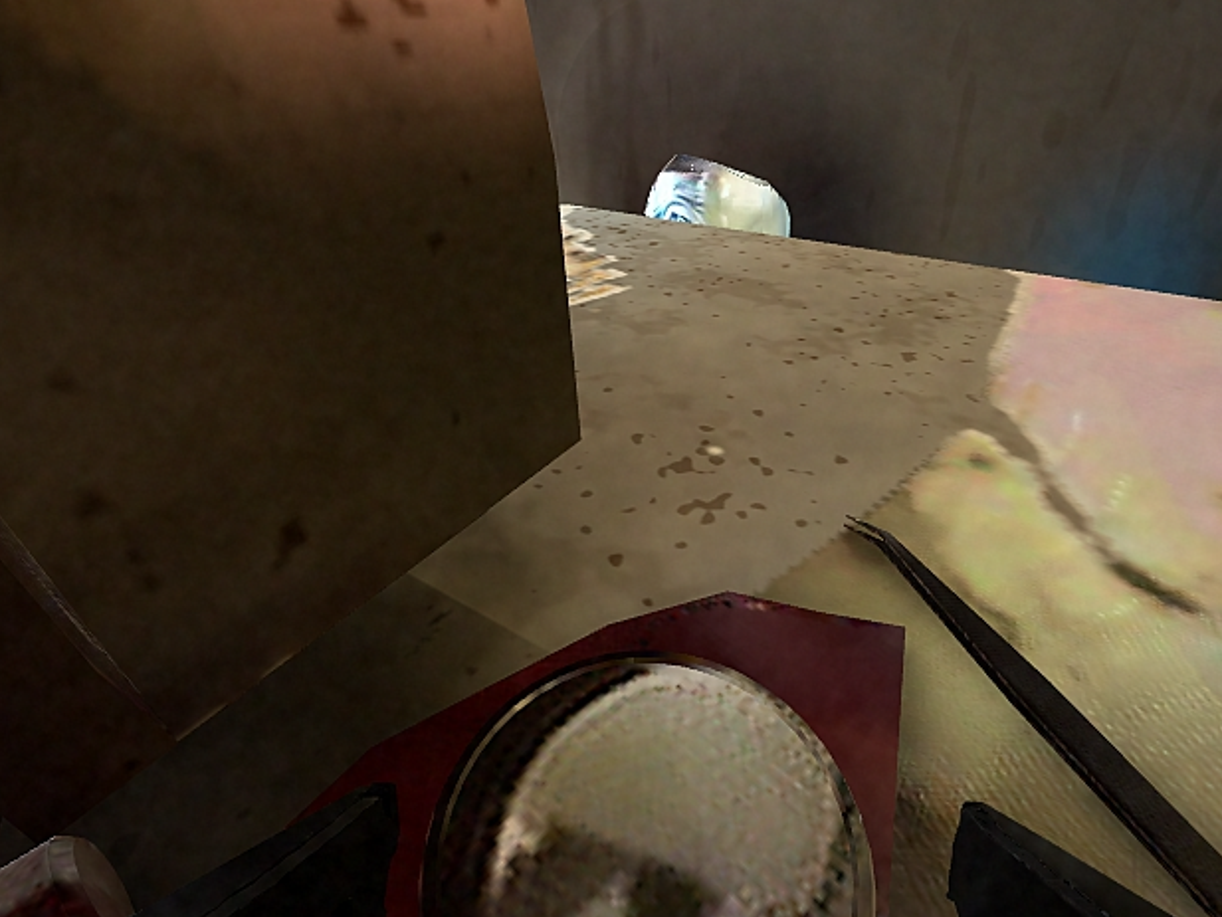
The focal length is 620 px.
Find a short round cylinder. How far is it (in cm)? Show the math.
Location: (658, 811)
Endpoints: (423, 849), (868, 849)
Size in pixels = 868 − 423 = 445 px
Actual size ≈ 5.8 cm
Distance = focal length × actual size ÷ size in pixels = 620 × 5.8 ÷ 445 = 8.1 cm
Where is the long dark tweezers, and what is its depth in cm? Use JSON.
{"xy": [1149, 809], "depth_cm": 11.0}
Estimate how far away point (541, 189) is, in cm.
10.4
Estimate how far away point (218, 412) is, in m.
0.071
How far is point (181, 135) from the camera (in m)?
0.062
